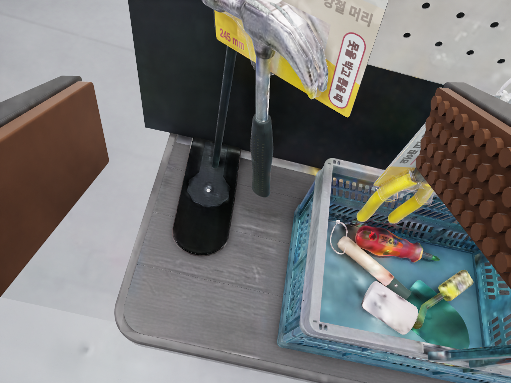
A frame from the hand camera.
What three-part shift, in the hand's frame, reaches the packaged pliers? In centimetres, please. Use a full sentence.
12.8 cm to the right, 14.0 cm down and 20.5 cm forward to get there.
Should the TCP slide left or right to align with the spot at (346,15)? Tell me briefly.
Looks like right.
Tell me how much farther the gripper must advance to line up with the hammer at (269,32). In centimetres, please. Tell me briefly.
That'd be 16.4 cm.
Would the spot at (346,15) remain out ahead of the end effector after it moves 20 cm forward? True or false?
False
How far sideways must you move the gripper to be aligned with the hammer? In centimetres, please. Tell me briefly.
Around 0.5 cm to the right.
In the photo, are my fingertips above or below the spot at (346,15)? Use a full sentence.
In the photo, the fingertips are below the spot at (346,15).
